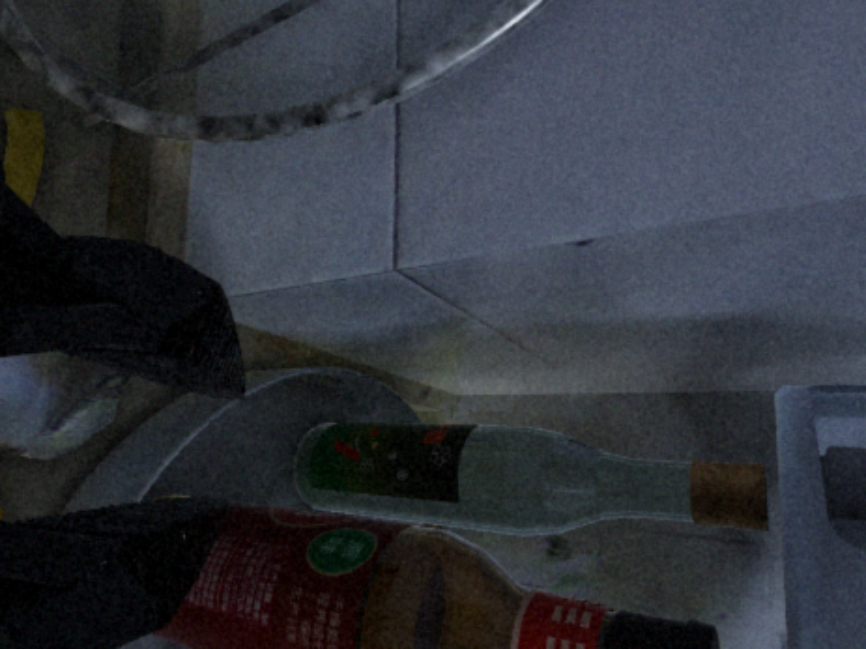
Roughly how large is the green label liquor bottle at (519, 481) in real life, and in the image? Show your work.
Real size ~ 21.7 cm
Edge pixels: (293, 469), (689, 490)
Size in pixels = sqrt((689 - 293)**2 + (490 - 469)**2) = 397 px
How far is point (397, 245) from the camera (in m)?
0.198
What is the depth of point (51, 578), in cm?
10.3
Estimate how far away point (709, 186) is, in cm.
14.5
